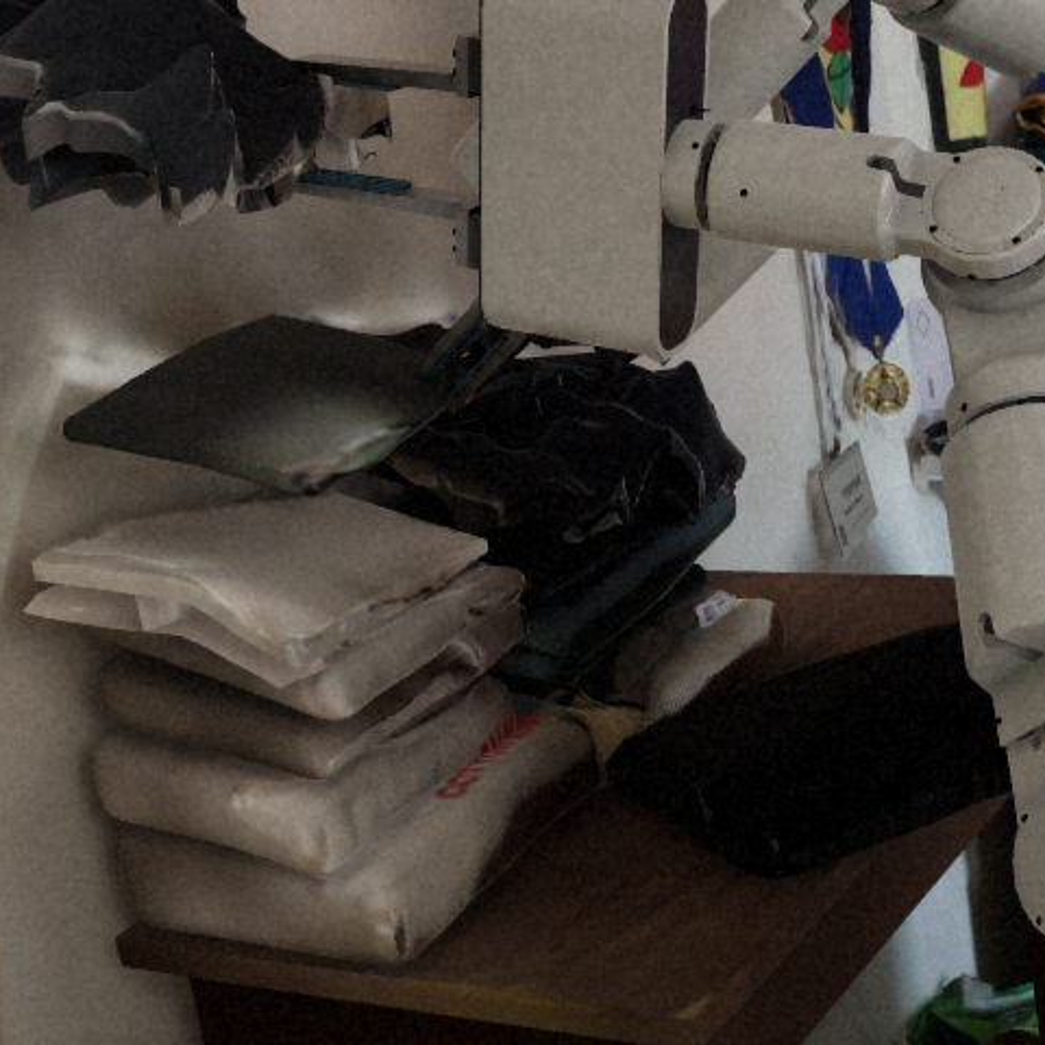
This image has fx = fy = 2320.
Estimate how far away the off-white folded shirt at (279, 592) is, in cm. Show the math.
True size ≈ 22.4 cm
Opposite edges: (54, 618), (458, 572)
Apparent size = sqrt((458 - 54)^2 + (618 - 572)^2) = 407 px
Distance = focal length * true size / apparent size = 2320 * 22.4 / 407 = 127.7 cm
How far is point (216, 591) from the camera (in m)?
1.15
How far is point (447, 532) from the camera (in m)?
1.32
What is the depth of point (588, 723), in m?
1.36
